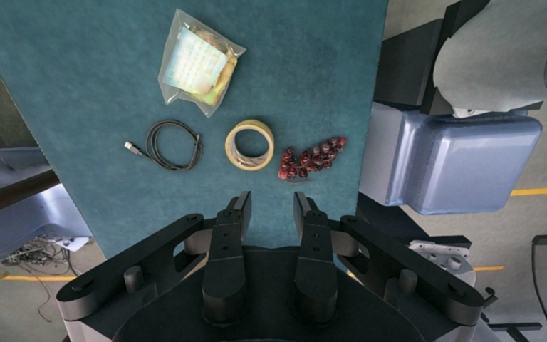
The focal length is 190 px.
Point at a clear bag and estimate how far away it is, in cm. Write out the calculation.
Position in the image: (199, 64)
Edges: (178, 98), (211, 29)
Size in pixels = √((211 − 178)² + (98 − 29)²) = 76 px
True size ≈ 12.5 cm
Depth = focal length × true size ÷ size in pixels = 190 × 12.5 ÷ 76 = 31.2 cm
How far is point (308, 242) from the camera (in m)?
0.076
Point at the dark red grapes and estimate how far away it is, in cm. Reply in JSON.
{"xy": [292, 173], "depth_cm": 39.1}
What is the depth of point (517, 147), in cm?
38.1
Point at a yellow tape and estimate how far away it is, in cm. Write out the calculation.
Position in the image: (233, 153)
Edges: (249, 119), (249, 170)
Size in pixels = 170 − 119 = 51 px
True size ≈ 9.9 cm
Depth = focal length × true size ÷ size in pixels = 190 × 9.9 ÷ 51 = 36.9 cm
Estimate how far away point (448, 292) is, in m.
0.060
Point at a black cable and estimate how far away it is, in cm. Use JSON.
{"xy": [127, 144], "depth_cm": 40.7}
